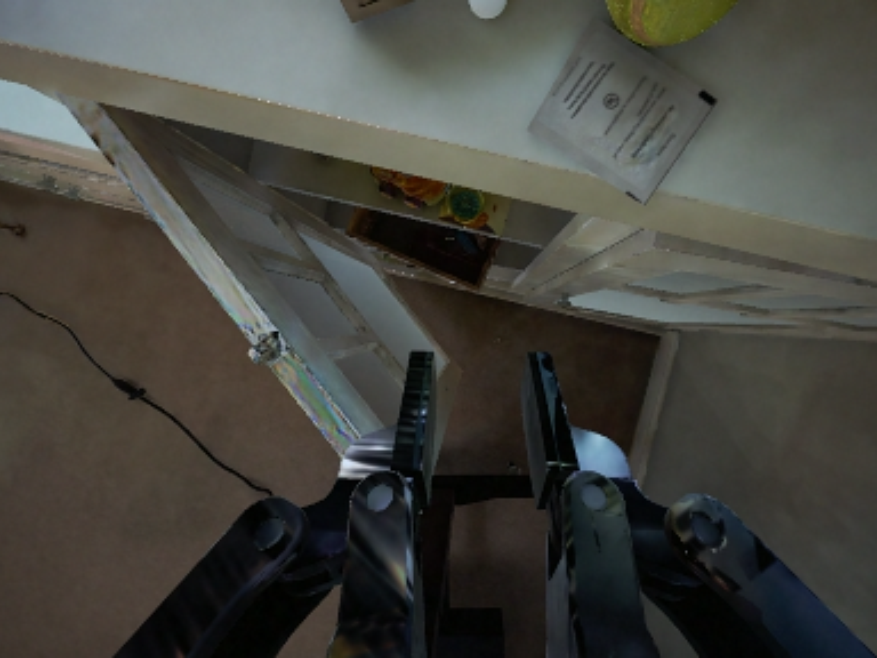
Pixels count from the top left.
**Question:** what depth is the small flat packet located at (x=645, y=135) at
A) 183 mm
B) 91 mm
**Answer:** A)

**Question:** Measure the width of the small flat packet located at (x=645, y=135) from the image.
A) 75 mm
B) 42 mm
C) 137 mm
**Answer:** A)

